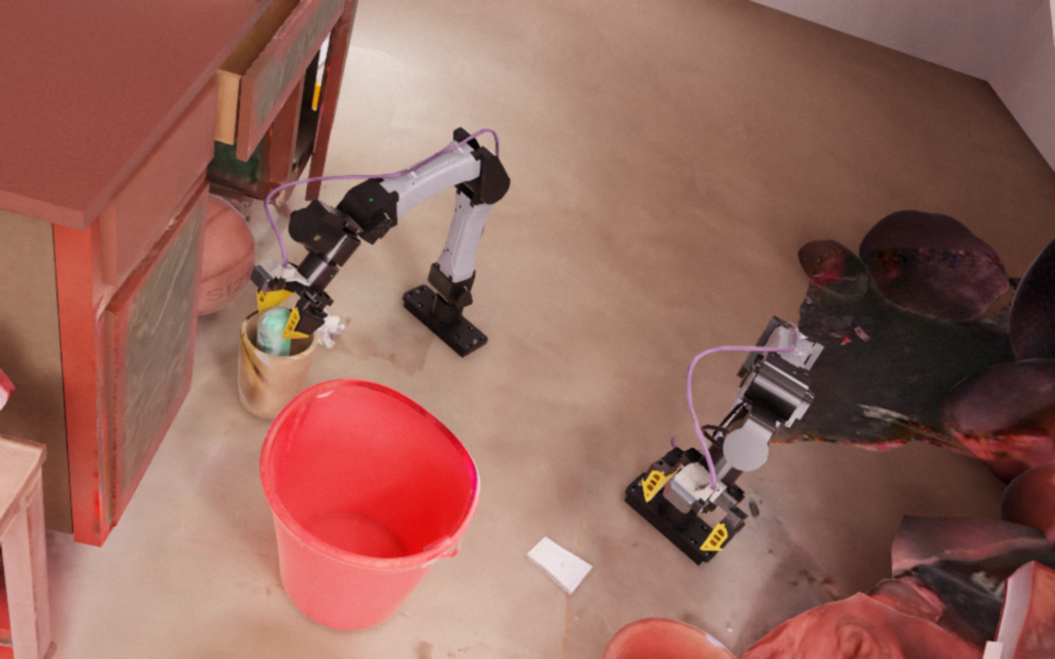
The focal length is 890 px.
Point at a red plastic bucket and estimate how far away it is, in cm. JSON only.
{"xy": [405, 474], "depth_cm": 141.5}
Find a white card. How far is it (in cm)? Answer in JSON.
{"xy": [559, 570], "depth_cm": 152.4}
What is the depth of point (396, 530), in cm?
146.5
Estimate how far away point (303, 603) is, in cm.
130.6
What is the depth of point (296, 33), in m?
1.218
